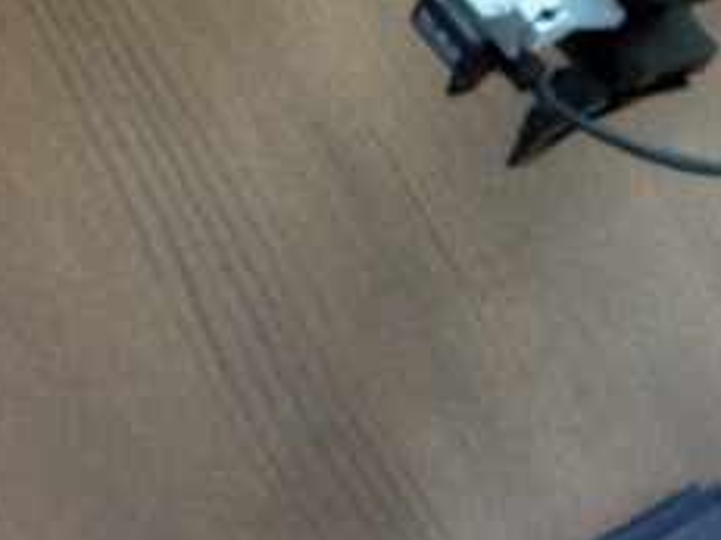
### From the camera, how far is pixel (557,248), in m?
3.36

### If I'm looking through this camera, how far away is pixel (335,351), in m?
3.33

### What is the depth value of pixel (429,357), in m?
3.34

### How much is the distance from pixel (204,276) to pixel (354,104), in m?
0.11

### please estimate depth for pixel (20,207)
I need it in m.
3.35

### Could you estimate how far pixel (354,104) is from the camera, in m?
3.38

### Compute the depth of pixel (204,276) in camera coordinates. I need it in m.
3.34

